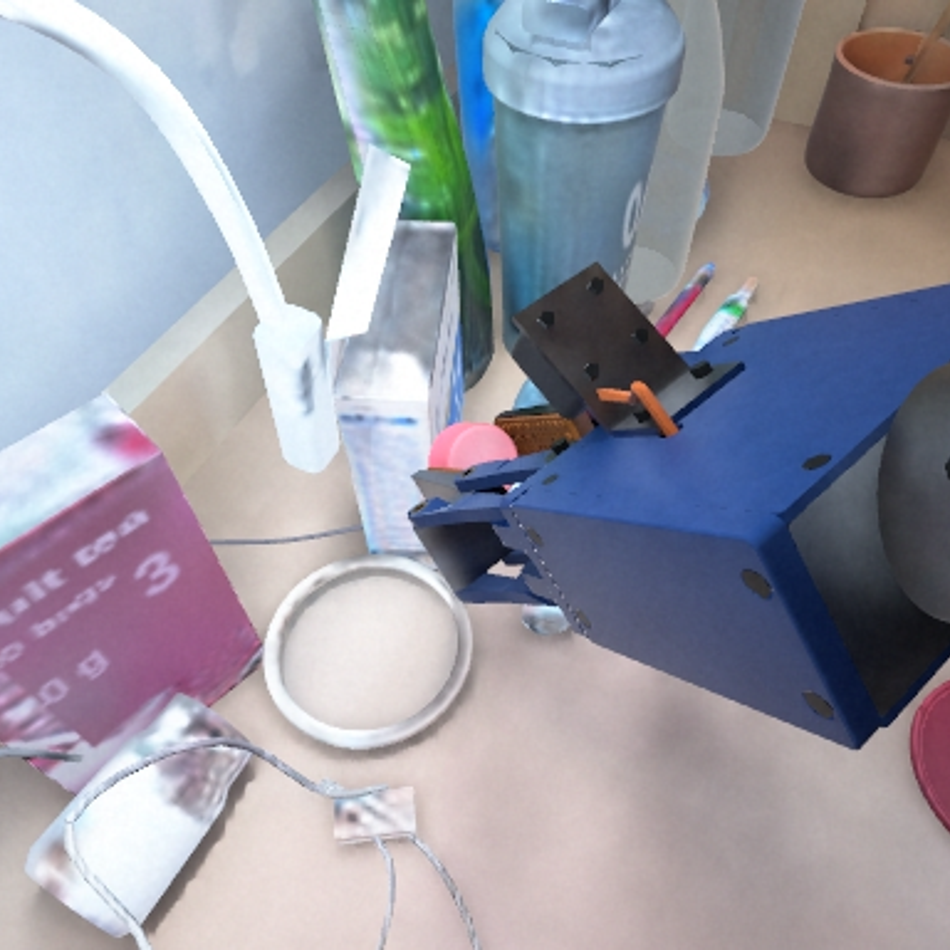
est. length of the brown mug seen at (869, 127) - 13 cm
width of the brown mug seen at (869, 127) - 9 cm
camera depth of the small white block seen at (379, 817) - 33 cm
